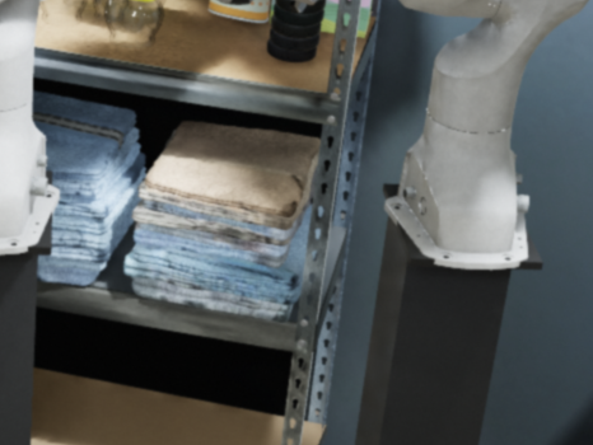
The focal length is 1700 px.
* **the point at [219, 436]-the folded towel located at [178, 296] closer to camera:** the folded towel located at [178, 296]
* **depth of the point at [446, 270]:** 220 centimeters
* **3D distance between the point at [387, 286] and the point at [423, 172]:** 21 centimeters
* **measured depth of the point at [303, 248]:** 274 centimeters
* **the point at [234, 338] z distance from camera:** 276 centimeters
* **more distant of the point at [173, 252] / the point at [423, 172]:** the point at [173, 252]
* **the point at [387, 286] distance to camera:** 230 centimeters
